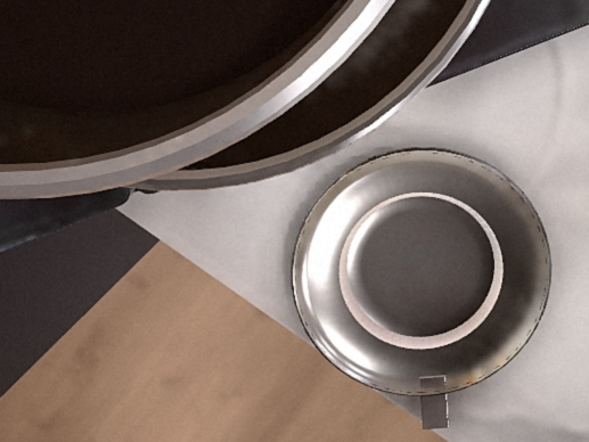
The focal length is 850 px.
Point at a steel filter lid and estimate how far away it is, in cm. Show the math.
Pixel: (458, 259)
Opposite edges: (333, 365), (509, 177)
Span in pixels = sqrt((509 - 333)**2 + (365 - 177)**2) = 258 px
Real span ~ 7.3 cm
Distance from the camera = focal length * real span / span in pixels = 850 * 7.3 / 258 = 24.1 cm
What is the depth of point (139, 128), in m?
0.07
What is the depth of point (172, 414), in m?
1.16
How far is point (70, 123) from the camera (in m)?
0.08
